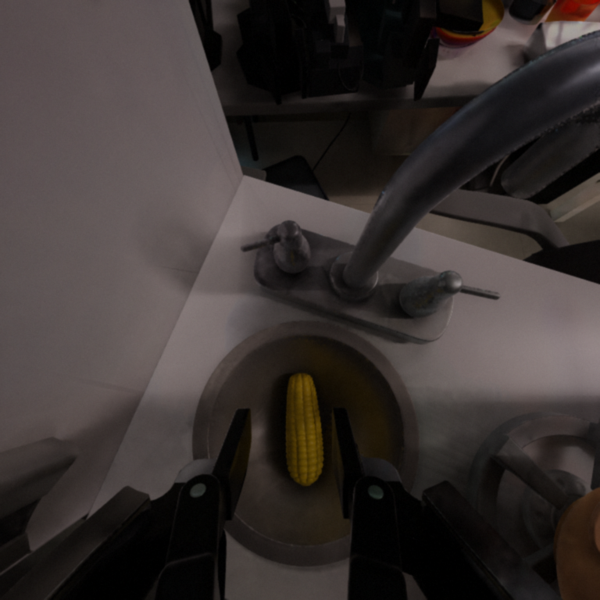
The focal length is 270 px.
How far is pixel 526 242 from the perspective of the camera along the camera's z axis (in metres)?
1.18

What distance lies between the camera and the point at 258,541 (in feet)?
0.60

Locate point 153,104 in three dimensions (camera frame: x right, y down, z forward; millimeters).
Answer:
(-70, -93, 128)

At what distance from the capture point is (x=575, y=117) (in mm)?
74

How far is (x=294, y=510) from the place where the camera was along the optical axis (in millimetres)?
208

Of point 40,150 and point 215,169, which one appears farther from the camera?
point 215,169

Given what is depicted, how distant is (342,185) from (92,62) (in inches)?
49.17

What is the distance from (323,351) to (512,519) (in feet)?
0.56

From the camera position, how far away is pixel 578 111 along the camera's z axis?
0.235 ft

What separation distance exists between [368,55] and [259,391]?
0.76m

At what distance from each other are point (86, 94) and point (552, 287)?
31.8cm

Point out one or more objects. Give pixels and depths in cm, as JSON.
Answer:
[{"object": "tap knob", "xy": [286, 255], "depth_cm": 18.0}, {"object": "tap spout", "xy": [531, 110], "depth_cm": 7.0}, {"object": "yellow corn cob", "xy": [303, 469], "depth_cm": 20.9}]

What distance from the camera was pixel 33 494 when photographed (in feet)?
0.36

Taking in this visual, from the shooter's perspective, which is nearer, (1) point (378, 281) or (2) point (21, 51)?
(2) point (21, 51)

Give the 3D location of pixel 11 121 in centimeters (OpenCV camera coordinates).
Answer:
(-8.7, -5.4, 8.1)

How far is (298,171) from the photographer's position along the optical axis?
1093 millimetres

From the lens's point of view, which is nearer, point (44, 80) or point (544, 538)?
point (44, 80)

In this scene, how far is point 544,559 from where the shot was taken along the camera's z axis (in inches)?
6.28
